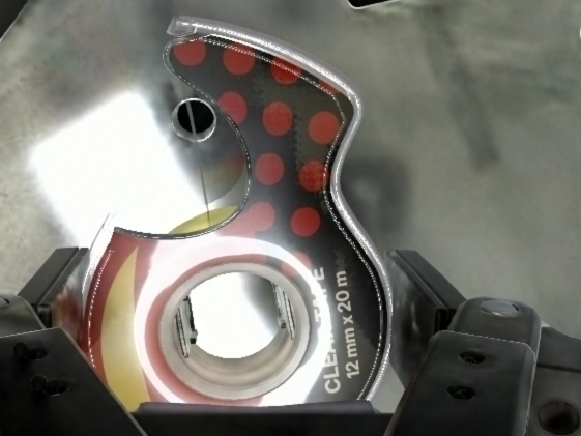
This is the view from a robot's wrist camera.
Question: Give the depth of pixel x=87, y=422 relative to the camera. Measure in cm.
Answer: 6.5 centimeters

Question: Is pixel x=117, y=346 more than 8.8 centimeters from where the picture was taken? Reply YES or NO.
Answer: YES

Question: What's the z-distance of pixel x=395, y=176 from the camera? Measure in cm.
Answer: 17.9 centimeters

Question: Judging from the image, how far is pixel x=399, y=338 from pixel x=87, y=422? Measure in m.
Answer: 0.086 meters

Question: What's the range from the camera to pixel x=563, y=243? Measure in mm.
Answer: 188 millimeters

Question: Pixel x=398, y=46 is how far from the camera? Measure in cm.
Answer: 17.3 centimeters

